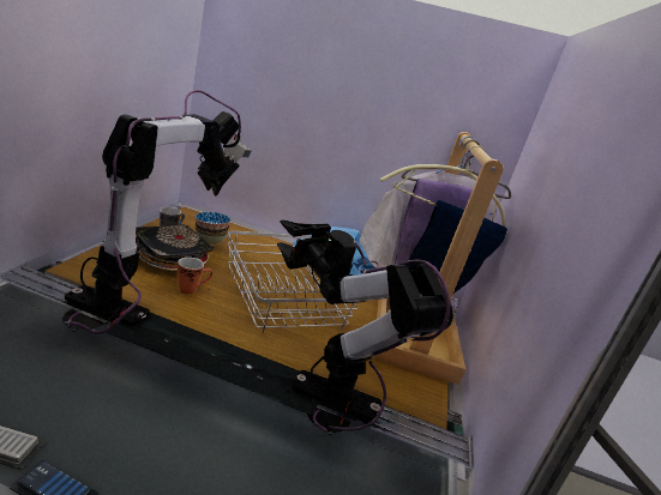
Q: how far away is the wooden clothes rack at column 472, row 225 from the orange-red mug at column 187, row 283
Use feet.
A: 2.5 ft.
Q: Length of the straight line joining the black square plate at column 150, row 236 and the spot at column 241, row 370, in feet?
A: 2.0 ft.
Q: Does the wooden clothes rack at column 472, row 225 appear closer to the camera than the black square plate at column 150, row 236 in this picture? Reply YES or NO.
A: YES.
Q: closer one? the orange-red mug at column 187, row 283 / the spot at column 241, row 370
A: The spot at column 241, row 370.
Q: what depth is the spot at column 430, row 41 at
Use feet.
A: 4.9 ft.
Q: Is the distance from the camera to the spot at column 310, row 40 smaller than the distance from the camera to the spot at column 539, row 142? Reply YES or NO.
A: NO.
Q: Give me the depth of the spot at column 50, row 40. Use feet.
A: 3.5 ft.
